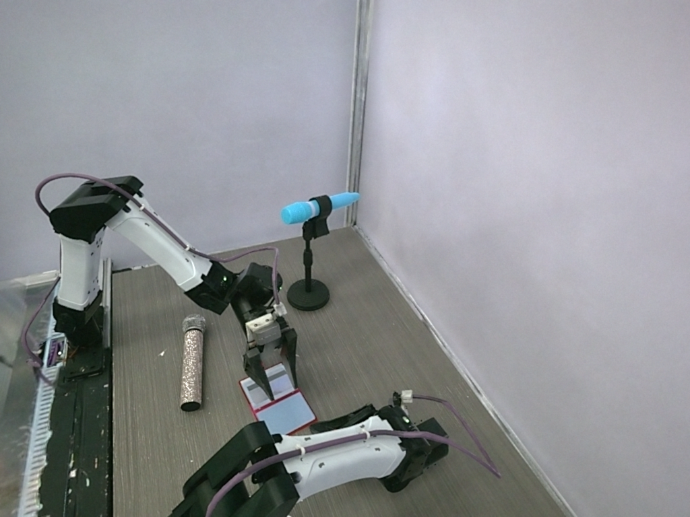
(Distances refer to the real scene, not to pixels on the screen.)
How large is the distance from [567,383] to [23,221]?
1.246 metres

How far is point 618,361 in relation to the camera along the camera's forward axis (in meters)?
0.606

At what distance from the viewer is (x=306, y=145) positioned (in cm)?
122.1

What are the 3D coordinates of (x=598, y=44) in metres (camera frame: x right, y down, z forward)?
(0.320, -0.271, 0.536)

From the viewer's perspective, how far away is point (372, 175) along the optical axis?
1230 mm

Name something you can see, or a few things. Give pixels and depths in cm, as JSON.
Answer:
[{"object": "light blue microphone", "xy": [301, 213], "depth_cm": 89.8}, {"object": "glittery cylinder", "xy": [193, 353], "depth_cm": 89.6}, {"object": "black stand", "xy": [306, 300], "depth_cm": 106.5}]

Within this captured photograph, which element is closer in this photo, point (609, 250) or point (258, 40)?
point (609, 250)

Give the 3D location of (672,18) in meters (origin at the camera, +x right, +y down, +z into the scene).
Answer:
(0.352, -0.258, 0.456)

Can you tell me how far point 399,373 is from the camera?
0.931 m

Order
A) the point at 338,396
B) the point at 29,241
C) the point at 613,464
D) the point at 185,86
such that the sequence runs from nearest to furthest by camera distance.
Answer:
the point at 613,464 → the point at 338,396 → the point at 185,86 → the point at 29,241

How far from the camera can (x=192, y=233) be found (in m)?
1.247

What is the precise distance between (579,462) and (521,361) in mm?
184

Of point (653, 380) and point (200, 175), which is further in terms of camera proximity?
point (200, 175)

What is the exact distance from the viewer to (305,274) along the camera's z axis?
1050 mm

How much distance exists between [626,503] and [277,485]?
56.6cm

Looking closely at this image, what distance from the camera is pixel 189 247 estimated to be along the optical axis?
2.467 ft

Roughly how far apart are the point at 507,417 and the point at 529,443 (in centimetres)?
6.4

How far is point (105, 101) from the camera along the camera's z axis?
96.0cm
